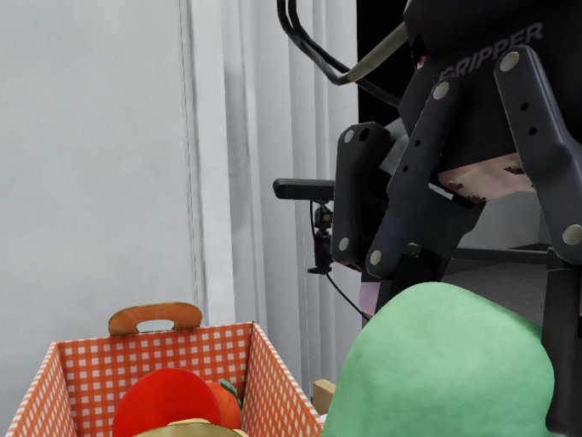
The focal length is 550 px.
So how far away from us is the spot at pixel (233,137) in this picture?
roughly 202.7 cm
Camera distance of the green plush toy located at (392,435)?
roughly 12.7 cm
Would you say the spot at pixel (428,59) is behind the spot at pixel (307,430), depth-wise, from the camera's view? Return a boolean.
false
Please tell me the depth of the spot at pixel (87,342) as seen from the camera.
roughly 46.8 cm
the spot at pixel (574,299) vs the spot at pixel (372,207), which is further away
the spot at pixel (372,207)
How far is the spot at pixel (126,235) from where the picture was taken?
roughly 61.2 cm
